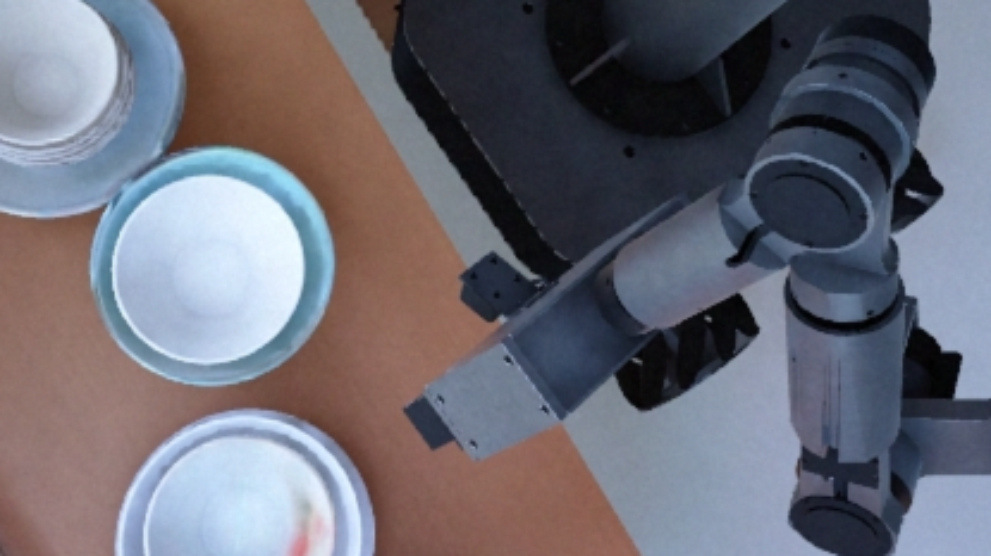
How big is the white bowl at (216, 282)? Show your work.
Actual size ≈ 11.7 cm
Edges: (141, 337), (276, 201)
Apparent size = √((276 − 141)² + (337 − 201)²) = 192 px
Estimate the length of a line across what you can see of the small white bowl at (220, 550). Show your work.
Actual size ≈ 11.5 cm
Edges: (143, 532), (336, 532)
Apparent size = 336 − 143 = 193 px
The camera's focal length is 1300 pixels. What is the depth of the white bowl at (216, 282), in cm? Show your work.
Distance from the camera = focal length × actual size / apparent size = 1300 × 11.7 / 192 = 79.2 cm
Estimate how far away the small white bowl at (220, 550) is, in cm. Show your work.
Distance from the camera = focal length × actual size / apparent size = 1300 × 11.5 / 193 = 77.5 cm
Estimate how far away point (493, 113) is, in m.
1.360
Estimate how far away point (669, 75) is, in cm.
135.5
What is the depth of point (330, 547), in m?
0.788
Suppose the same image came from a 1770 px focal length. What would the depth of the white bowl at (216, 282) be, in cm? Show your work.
Distance from the camera = focal length × actual size / apparent size = 1770 × 11.7 / 192 = 107.9 cm
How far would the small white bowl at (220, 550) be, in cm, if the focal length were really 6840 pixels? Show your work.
Distance from the camera = focal length × actual size / apparent size = 6840 × 11.5 / 193 = 407.6 cm
